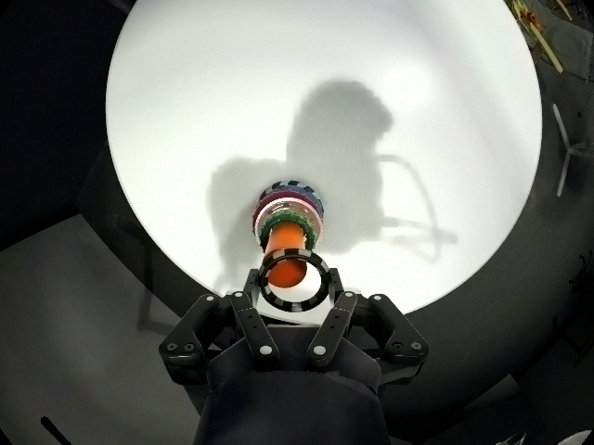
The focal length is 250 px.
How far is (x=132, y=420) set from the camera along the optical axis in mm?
857

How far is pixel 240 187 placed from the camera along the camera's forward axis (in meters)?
0.383

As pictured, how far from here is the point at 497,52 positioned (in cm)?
29.4

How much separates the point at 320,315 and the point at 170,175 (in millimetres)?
375

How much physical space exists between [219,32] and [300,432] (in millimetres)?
456

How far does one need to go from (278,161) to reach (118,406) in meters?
1.558

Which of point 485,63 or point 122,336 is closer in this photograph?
point 485,63

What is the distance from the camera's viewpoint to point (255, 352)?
10.3 cm

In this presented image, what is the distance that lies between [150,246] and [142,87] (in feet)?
5.050

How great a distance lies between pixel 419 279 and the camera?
0.438 meters

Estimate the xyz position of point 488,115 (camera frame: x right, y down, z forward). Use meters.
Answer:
(0.358, -0.200, 0.338)

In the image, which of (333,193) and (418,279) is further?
(418,279)

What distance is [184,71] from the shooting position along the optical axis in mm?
322

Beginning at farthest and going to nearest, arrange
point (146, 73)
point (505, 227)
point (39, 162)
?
1. point (39, 162)
2. point (505, 227)
3. point (146, 73)

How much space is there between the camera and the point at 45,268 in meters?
0.988

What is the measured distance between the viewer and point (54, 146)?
861 mm

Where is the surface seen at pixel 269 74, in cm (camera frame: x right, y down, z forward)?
(-4.1, -22.3, 32.9)
